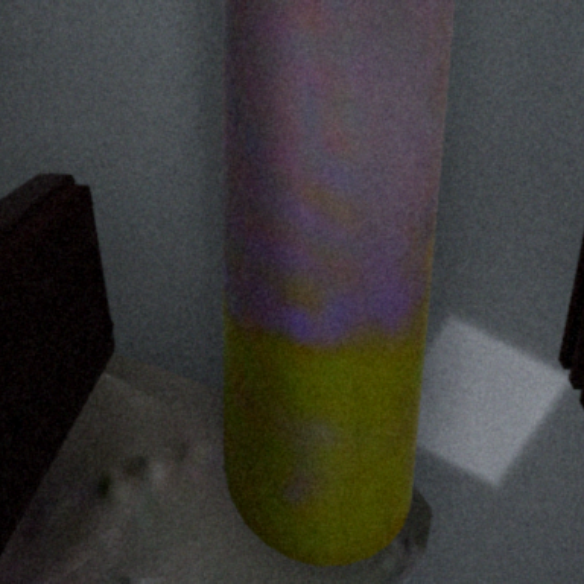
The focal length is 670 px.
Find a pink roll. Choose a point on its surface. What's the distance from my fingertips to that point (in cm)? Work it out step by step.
Where the fingertips would meet: at (340, 274), depth ~ 7.7 cm
Pink roll: at (330, 358), depth ~ 9.0 cm
Forward = object depth - fingertip depth = 9.0 - 7.7 = 1.3 cm
Right of the fingertips ~ -0.1 cm
Down from the fingertips ~ 1.1 cm
Total distance = sqrt(forward**2 + right**2 + down**2) = sqrt(1.3**2 + (-0.1)**2 + 1.1**2) = 1.7 cm
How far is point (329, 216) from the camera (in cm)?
8.4
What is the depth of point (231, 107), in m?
0.088
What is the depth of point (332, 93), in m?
0.080
